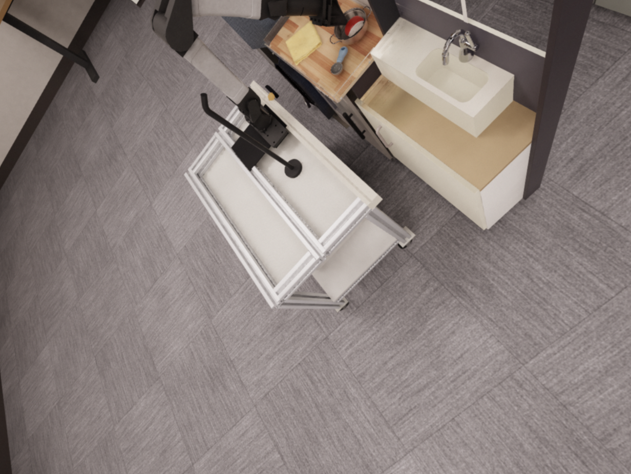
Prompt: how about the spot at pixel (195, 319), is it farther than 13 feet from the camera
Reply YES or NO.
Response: NO

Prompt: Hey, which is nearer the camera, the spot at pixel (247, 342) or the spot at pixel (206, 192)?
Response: The spot at pixel (206, 192)

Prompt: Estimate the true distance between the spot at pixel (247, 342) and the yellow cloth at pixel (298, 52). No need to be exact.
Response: 4 feet

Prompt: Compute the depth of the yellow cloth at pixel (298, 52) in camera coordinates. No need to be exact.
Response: 3 feet

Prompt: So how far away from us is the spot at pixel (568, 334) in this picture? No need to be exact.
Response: 3 feet

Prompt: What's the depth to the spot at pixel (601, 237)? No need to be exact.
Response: 3 feet

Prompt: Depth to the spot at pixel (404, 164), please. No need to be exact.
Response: 4 feet

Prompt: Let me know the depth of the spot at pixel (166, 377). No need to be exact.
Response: 6 feet

